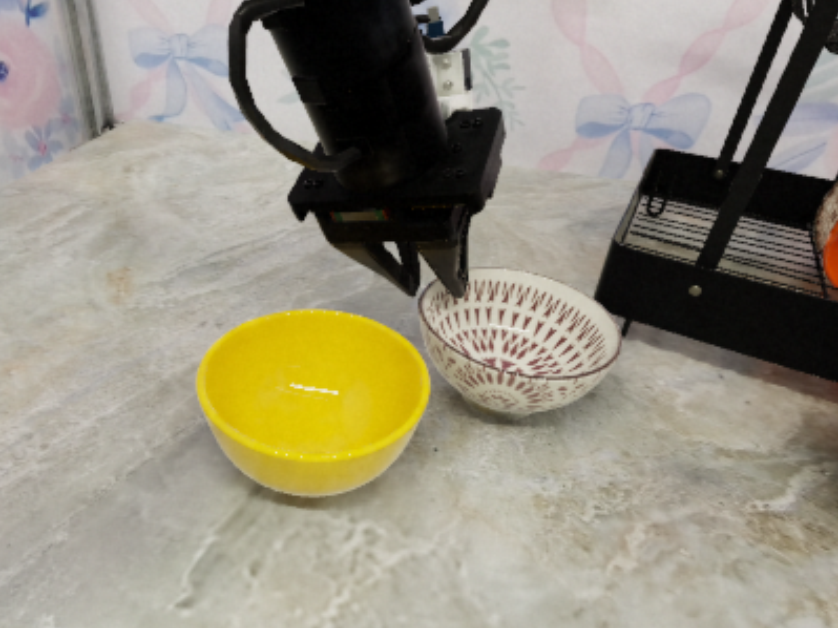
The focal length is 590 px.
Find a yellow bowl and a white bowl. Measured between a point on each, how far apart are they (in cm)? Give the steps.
Yellow bowl: pixel (278, 427), depth ~ 32.4 cm
White bowl: pixel (547, 326), depth ~ 38.4 cm
Offset across the image ~ 17.6 cm
Depth offset = 38.4 - 32.4 = 6.0 cm
Straight-line distance = sqrt(offset across the image**2 + depth offset**2) = sqrt(17.6**2 + 6.0**2) = 18.6 cm
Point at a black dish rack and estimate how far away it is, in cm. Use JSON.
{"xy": [797, 345], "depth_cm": 36.6}
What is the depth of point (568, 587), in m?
0.266
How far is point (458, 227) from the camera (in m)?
0.291
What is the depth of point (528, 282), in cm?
38.7
